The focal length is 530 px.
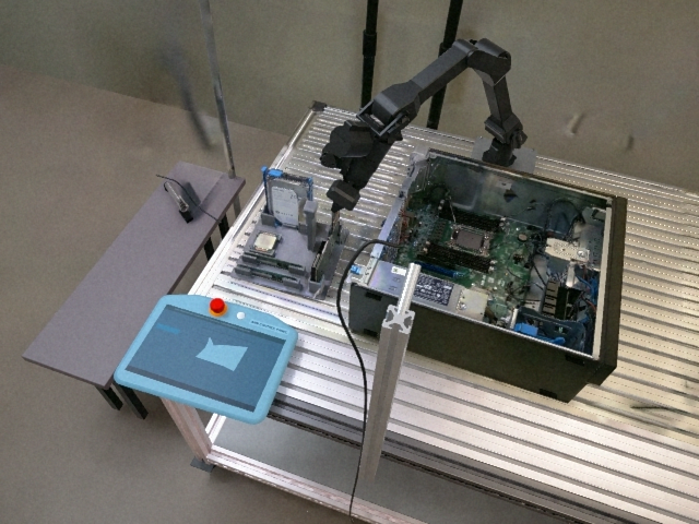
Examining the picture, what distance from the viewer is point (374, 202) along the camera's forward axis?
1.329m

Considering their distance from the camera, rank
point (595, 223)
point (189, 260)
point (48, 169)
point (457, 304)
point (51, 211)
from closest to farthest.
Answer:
point (457, 304)
point (595, 223)
point (189, 260)
point (51, 211)
point (48, 169)

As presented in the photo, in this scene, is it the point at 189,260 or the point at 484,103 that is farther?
the point at 484,103

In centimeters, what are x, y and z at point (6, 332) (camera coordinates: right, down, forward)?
(-116.7, 23.9, 180.7)

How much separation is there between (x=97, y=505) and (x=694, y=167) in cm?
226.8

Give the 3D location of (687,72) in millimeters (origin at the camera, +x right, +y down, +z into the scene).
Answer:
(1090, -611, 1715)

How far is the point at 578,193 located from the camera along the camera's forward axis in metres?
1.144

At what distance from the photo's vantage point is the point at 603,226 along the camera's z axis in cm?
113.6

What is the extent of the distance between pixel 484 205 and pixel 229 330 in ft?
2.142

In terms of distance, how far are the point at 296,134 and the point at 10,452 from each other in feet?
4.106

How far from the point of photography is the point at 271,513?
148.6 cm

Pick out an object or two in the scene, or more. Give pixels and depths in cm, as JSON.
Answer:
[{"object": "ram stick", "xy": [280, 262], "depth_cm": 116.3}, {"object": "teach pendant", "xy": [205, 331], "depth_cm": 104.9}, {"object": "open computer case", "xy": [466, 257], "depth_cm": 118.9}, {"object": "hard drive", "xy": [287, 193], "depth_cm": 116.4}]

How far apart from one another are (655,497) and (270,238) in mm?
896

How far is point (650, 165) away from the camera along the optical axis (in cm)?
200.1

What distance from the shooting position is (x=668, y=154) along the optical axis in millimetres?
1945

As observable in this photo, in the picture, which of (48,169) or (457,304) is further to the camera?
(48,169)

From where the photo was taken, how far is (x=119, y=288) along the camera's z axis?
150.0cm

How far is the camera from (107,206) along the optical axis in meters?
2.177
